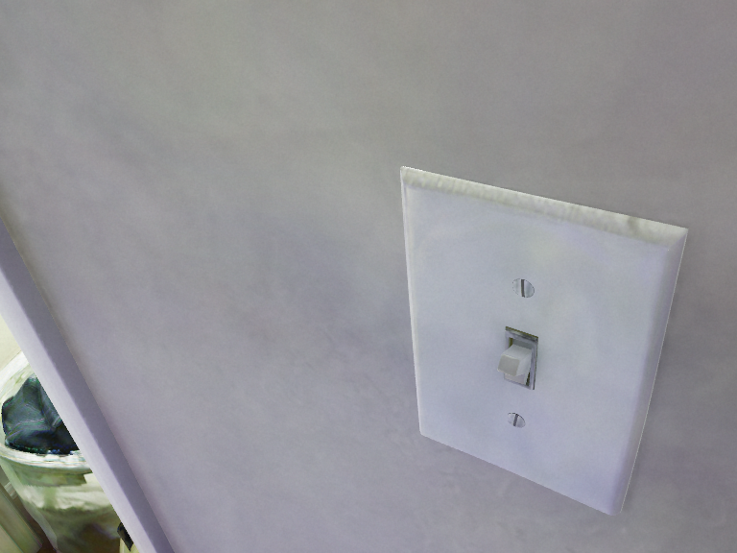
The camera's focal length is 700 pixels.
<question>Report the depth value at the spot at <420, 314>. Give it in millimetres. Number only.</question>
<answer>237</answer>
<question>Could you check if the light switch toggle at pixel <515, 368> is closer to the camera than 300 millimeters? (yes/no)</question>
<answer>yes</answer>
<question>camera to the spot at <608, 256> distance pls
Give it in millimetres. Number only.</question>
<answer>182</answer>
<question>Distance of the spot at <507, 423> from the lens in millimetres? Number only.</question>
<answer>249</answer>
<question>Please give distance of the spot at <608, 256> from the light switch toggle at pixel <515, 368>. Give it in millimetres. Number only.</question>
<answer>47</answer>
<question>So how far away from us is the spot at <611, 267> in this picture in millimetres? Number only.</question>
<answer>183</answer>
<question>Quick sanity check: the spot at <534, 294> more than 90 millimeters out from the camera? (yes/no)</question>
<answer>yes</answer>
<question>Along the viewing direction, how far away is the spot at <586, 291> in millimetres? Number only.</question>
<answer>193</answer>
